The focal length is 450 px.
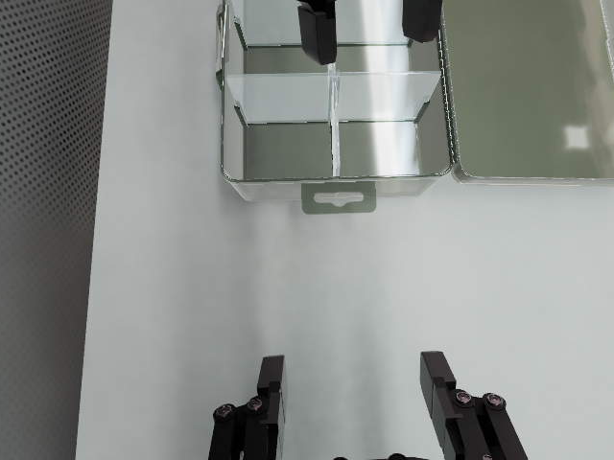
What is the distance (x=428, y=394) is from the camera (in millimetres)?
164

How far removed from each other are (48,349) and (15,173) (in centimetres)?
10.8

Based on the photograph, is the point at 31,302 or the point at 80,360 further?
the point at 80,360

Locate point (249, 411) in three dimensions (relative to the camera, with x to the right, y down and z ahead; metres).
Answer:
(-0.018, 0.058, 0.146)

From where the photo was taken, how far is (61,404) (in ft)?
0.905

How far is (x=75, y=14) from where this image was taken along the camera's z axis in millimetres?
329

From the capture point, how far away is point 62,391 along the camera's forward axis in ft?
0.917

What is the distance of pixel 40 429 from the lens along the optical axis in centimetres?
25.6

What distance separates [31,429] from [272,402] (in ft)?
0.583

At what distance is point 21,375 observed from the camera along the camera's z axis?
25.5 centimetres

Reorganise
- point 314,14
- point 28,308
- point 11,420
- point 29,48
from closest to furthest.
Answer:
point 314,14
point 11,420
point 28,308
point 29,48

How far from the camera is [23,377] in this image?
0.256 metres

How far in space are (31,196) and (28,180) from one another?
1.0cm

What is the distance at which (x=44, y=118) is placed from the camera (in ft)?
1.002

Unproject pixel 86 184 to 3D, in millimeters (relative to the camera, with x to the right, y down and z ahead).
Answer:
(-159, -33, 336)

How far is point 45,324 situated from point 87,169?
11.7cm

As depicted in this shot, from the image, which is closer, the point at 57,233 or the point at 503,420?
the point at 503,420

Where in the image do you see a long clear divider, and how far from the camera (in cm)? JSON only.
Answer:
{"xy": [358, 103], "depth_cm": 25.5}

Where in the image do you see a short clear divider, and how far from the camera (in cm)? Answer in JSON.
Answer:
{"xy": [337, 167], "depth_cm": 21.8}
